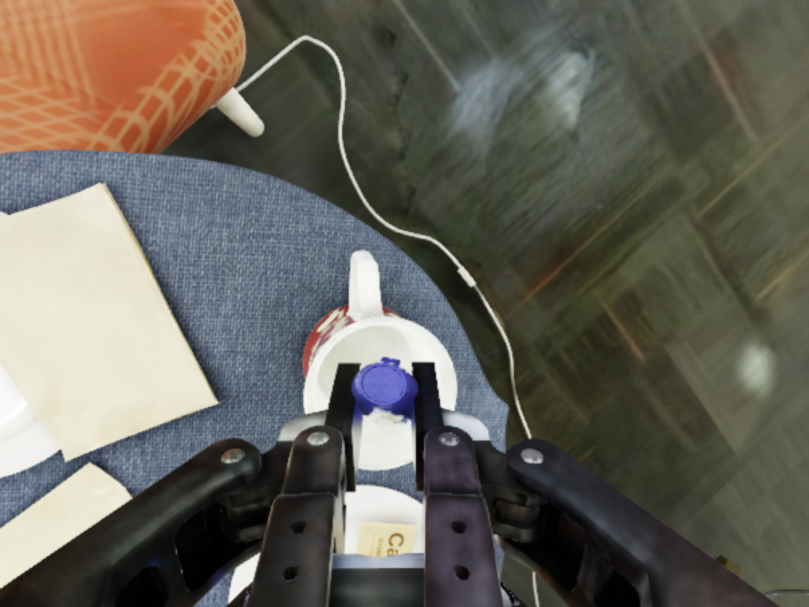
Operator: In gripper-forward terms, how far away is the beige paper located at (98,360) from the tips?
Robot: about 5.5 in
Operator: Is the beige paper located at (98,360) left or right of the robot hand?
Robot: left
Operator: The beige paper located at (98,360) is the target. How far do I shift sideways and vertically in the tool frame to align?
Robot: left 7.8 in, down 2.6 in
